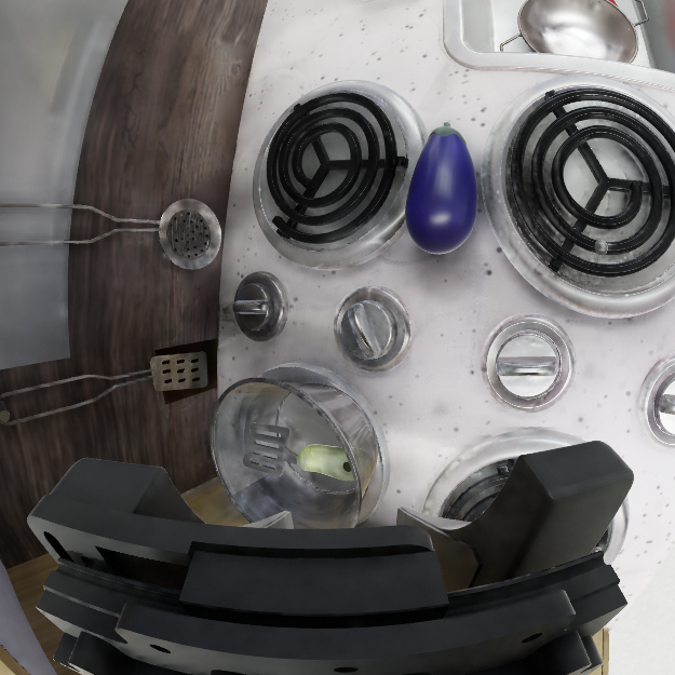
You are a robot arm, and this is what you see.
camera-to-purple eggplant at (447,208) distance:
14.8 centimeters.
3D distance between the metal slotted spatula at (157,375) and the silver round skimmer at (213,237):
11.1 centimeters.
the metal slotted spatula at (157,375) vs the point at (472,176) farther:
The metal slotted spatula at (157,375).
the point at (203,296) depth from viewpoint:
27.2 centimeters.
the silver round skimmer at (213,237) z distance from camera:
24.9 centimeters.
distance camera to the point at (431,239):
15.7 centimeters.
est. distance the purple eggplant at (447,208) to the point at (431,239):
1.7 centimeters.
